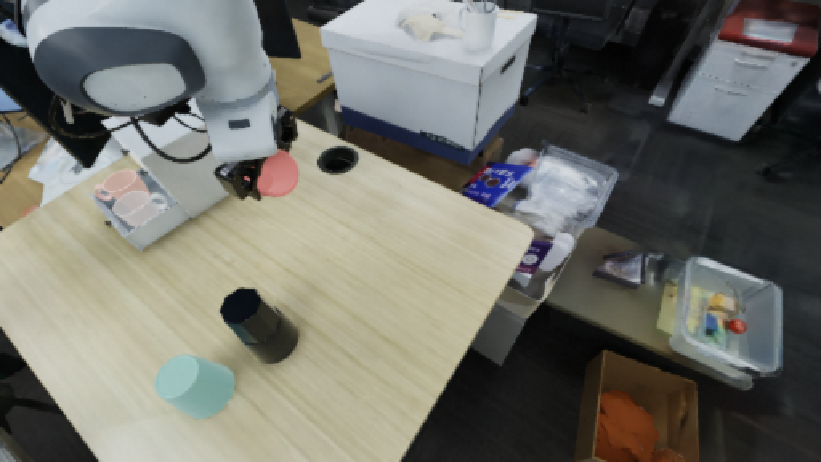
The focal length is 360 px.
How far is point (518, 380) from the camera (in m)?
1.357
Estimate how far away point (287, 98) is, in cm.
127.2
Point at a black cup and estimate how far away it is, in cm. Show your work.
Position in the image: (254, 315)
Endpoints: (242, 341), (275, 308)
Span in the image = sqrt((275 - 242)**2 + (341 - 308)**2) = 47 px
Actual span ~ 6.1 cm
Depth = focal length * actual span / span in the image = 360 * 6.1 / 47 = 46.7 cm
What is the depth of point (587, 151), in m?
2.088
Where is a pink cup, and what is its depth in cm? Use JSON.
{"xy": [129, 177], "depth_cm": 72.8}
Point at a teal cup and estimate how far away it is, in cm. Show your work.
Position in the image: (201, 384)
Endpoints: (160, 367), (227, 401)
Span in the image = sqrt((227 - 160)**2 + (401 - 367)**2) = 75 px
Actual span ~ 10.2 cm
Depth = focal length * actual span / span in the image = 360 * 10.2 / 75 = 49.0 cm
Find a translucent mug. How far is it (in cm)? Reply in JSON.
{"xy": [140, 201], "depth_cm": 69.5}
